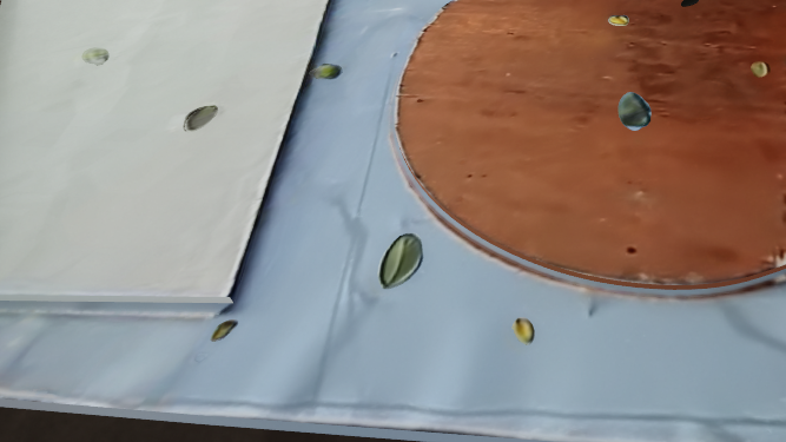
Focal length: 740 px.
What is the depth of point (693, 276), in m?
0.585
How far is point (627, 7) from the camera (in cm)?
79.6
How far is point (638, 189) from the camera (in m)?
0.647
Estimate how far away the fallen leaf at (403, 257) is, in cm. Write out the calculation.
Real span ≈ 5.5 cm
Edge pixels: (379, 282), (421, 240)
Apparent span = √((421 − 379)² + (282 − 240)²) = 59 px
Depth = focal length × real span / apparent span = 740 × 5.5 / 59 = 69.0 cm
